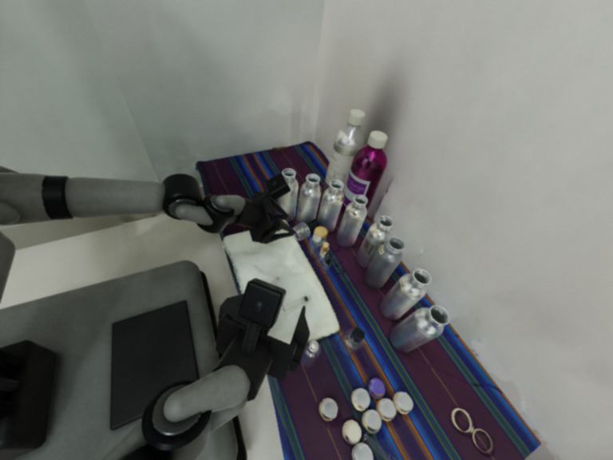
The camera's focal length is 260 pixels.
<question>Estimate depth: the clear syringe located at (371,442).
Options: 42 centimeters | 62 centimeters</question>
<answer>42 centimeters</answer>
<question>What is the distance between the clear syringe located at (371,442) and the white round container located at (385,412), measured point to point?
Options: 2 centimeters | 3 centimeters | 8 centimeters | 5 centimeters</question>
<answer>5 centimeters</answer>
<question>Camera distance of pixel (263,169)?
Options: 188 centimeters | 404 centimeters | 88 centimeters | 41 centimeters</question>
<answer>88 centimeters</answer>
